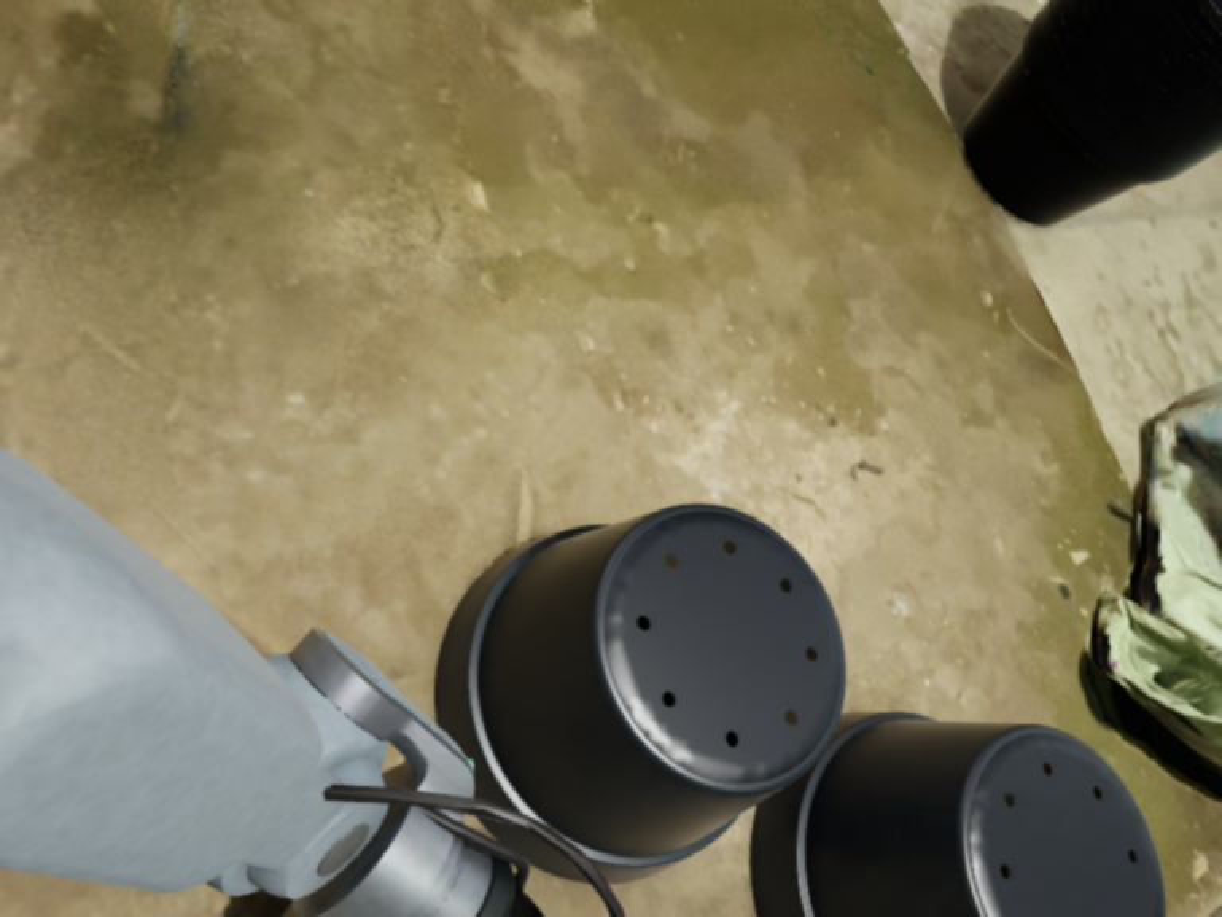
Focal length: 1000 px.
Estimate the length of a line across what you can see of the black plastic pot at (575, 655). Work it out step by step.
True size ≈ 19.3 cm
Edges: (567, 530), (720, 835)
Size in pixels = √((720 - 567)² + (835 - 530)²) = 341 px
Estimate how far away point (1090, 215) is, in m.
1.148
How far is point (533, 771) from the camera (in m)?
0.536
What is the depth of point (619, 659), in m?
0.484
